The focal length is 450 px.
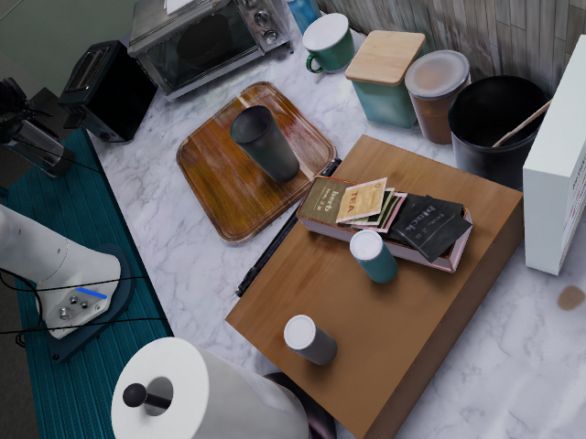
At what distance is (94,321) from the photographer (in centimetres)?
103.1

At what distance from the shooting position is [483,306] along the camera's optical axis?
69.6 cm

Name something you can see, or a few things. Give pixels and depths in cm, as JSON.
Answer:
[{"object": "black tea bag packet", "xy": [434, 223], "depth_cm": 57.9}, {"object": "small teal-blue container", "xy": [385, 271], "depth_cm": 61.6}, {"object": "dark gray cup", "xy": [260, 147], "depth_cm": 85.0}, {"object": "silver toaster oven", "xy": [245, 33], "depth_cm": 113.2}, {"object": "black toaster", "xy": [96, 80], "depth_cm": 119.7}]

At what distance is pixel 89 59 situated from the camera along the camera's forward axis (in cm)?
129.4

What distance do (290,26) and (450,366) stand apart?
0.978 metres

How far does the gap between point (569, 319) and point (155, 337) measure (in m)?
0.766

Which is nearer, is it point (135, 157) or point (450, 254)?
point (450, 254)

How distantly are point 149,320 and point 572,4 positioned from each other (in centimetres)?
92.6

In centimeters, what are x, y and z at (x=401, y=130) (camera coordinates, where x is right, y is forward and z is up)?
(22.2, 91.9, 18.3)

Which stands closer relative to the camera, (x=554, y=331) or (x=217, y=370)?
(x=217, y=370)

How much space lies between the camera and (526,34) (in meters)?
0.628

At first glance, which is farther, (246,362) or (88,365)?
(88,365)

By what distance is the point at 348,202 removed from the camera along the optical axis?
663 millimetres

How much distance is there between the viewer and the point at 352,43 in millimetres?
1050

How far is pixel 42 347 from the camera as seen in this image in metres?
1.090

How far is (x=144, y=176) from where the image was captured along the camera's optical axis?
1.212 m

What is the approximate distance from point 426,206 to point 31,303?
3.526 ft

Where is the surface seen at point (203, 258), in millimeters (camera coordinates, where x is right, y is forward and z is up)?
(-196, 987, -86)
